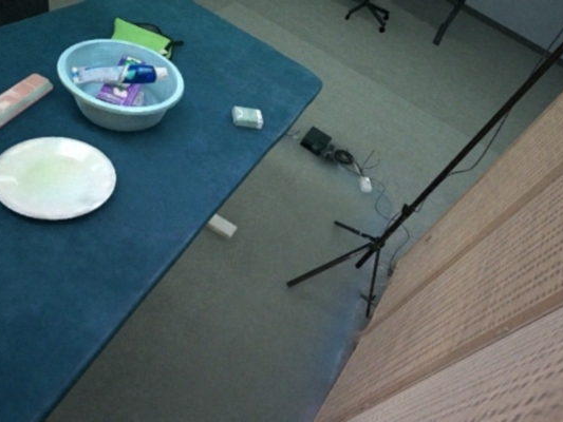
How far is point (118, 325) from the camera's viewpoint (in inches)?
25.13

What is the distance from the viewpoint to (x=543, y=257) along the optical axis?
28.49 inches

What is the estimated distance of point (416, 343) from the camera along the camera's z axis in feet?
3.265

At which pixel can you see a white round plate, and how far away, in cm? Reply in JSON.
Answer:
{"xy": [64, 185], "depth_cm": 75.4}

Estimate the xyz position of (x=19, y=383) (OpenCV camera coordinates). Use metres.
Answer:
(-0.355, 0.234, 0.544)

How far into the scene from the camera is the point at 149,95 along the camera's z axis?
0.997m

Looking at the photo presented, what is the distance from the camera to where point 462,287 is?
0.993 m

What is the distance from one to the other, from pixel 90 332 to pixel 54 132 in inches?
17.59

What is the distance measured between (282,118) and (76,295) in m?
0.714

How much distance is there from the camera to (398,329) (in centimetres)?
122.6

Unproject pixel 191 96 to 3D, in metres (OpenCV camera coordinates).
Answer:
(-0.236, -0.301, 1.057)

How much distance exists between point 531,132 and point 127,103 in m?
1.245

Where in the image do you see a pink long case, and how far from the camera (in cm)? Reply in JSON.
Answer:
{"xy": [27, 91], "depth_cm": 84.5}

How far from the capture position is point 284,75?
128.5 centimetres

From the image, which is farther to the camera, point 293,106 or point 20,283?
point 293,106

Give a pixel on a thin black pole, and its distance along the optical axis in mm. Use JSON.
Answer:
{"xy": [519, 94], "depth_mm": 1104}

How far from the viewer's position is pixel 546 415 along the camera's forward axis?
21.7cm

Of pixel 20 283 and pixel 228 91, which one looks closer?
pixel 20 283

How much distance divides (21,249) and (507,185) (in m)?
1.260

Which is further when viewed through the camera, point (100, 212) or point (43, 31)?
point (43, 31)
